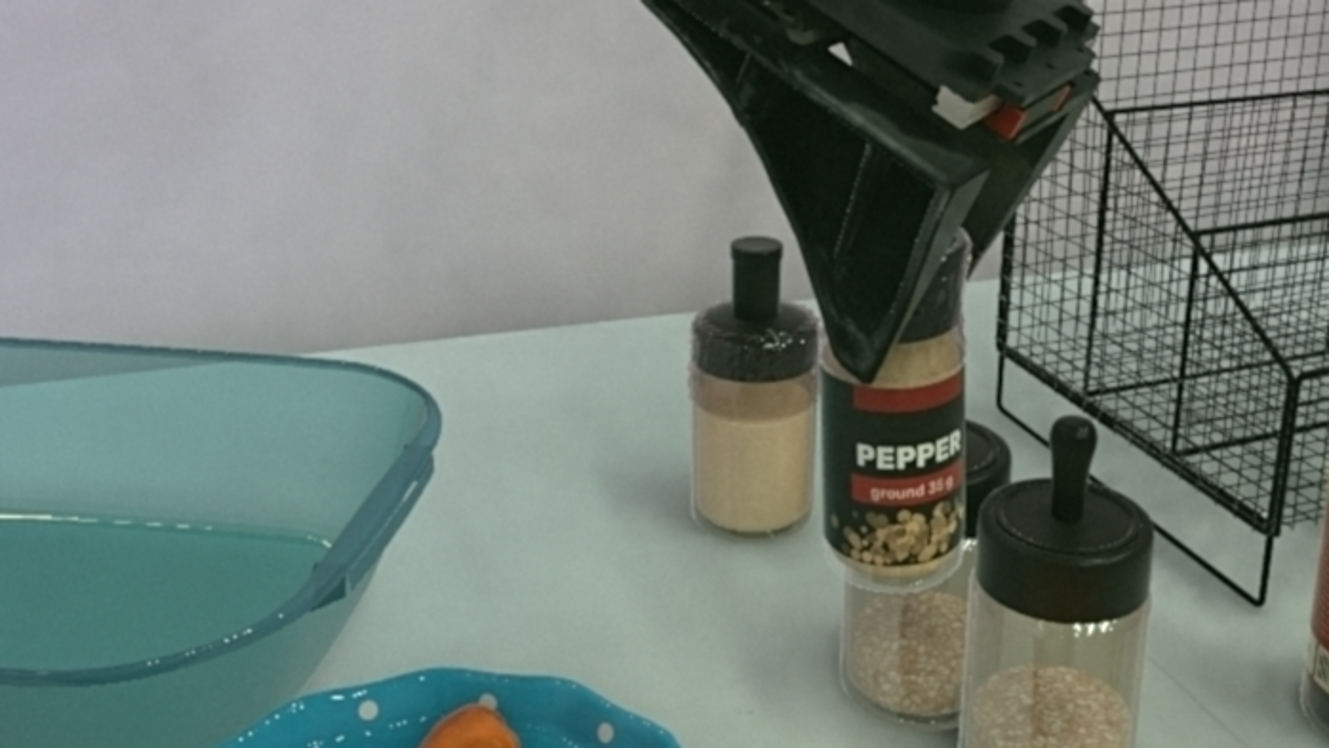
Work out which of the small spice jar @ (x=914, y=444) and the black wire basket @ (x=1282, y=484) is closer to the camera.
the small spice jar
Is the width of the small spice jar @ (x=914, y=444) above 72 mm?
no
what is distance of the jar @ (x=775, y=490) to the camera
721 mm
